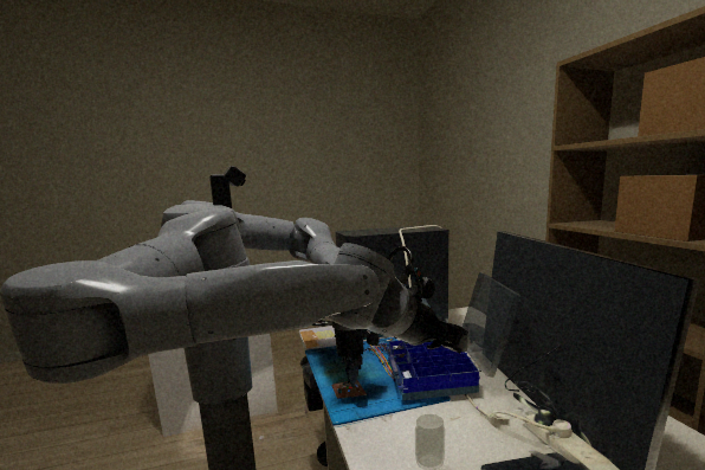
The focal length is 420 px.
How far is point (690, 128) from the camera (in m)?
1.324
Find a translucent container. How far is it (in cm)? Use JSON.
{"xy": [431, 449], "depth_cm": 77.2}
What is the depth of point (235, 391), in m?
0.921
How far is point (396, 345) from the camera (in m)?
1.241
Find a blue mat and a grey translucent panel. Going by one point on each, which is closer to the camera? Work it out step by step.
Blue mat: pixel (322, 369), depth: about 121.1 cm
Grey translucent panel: pixel (457, 379), depth: about 102.9 cm
Comparison: 102.9 < 121.1
Answer: grey translucent panel
